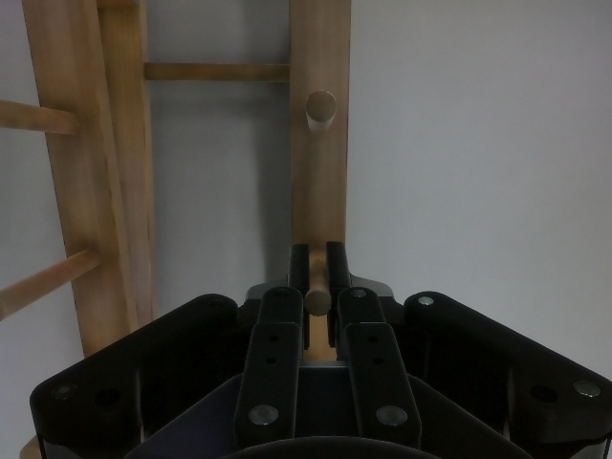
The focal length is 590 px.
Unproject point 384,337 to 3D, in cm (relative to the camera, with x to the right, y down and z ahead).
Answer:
(1.9, 2.6, 14.0)

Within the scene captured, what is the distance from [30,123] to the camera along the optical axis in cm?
18.7

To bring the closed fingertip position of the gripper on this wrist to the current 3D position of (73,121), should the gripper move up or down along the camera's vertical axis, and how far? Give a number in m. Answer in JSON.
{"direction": "up", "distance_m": 0.055}

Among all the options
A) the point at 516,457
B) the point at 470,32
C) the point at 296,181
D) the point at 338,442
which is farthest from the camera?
the point at 470,32

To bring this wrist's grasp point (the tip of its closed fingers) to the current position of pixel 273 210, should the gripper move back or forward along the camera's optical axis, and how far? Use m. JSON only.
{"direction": "forward", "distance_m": 0.113}

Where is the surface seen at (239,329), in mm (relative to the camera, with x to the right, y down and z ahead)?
(-18, 28, 162)

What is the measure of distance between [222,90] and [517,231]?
0.18 m

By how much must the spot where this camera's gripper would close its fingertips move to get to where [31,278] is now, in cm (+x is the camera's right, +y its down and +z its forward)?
(-9.5, 0.2, -2.1)

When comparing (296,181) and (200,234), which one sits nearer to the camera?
(296,181)

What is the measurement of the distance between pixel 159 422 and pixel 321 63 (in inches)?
5.50

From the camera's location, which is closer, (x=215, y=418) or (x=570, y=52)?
(x=215, y=418)

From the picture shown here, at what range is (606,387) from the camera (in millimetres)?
127

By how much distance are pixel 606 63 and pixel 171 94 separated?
236 mm

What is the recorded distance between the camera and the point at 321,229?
0.25 meters

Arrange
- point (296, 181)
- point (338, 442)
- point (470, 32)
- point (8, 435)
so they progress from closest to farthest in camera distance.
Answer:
point (338, 442) → point (296, 181) → point (470, 32) → point (8, 435)

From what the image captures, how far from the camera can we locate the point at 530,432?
123 mm

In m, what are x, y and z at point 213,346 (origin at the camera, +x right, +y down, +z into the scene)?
(-0.025, 0.032, 0.161)

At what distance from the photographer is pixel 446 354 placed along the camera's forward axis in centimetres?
16.2

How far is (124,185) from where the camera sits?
29.9 cm

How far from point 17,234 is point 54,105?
0.13 metres

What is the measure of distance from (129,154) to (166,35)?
2.80 inches

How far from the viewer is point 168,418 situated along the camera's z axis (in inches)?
5.98

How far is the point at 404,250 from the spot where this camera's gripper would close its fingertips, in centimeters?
12.6

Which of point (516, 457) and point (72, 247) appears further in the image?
point (72, 247)

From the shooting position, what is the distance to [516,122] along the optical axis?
0.32 metres

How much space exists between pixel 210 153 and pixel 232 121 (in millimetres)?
21

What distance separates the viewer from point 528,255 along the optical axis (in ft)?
1.08
